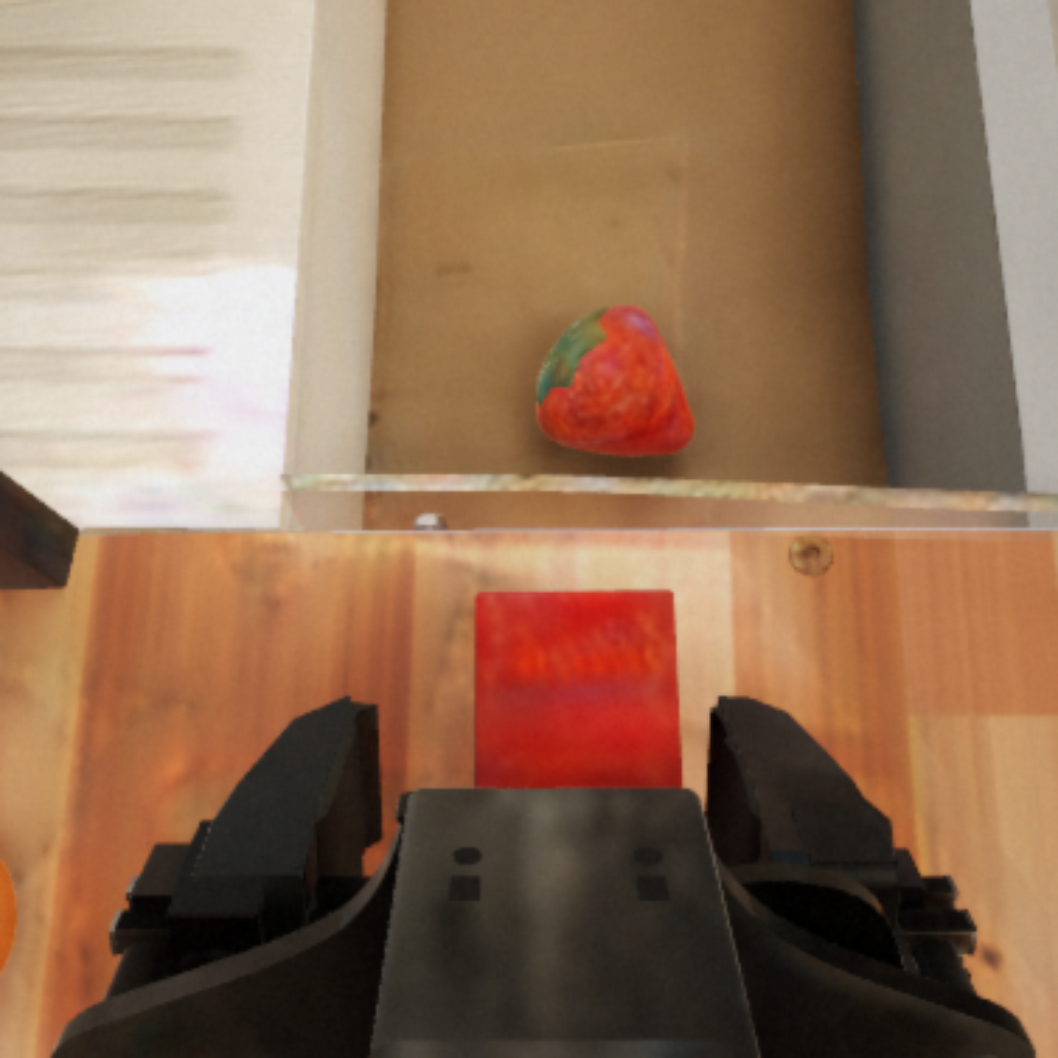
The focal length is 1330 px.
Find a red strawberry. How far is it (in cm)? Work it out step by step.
Position in the image: (646, 411)
Opposite edges: (614, 305), (614, 454)
Apparent size = 454 - 305 = 149 px
Actual size ≈ 3.9 cm
Depth = focal length × actual size / apparent size = 1330 × 3.9 / 149 = 34.8 cm
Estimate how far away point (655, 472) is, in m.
0.376
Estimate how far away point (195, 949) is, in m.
0.149
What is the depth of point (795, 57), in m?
0.415
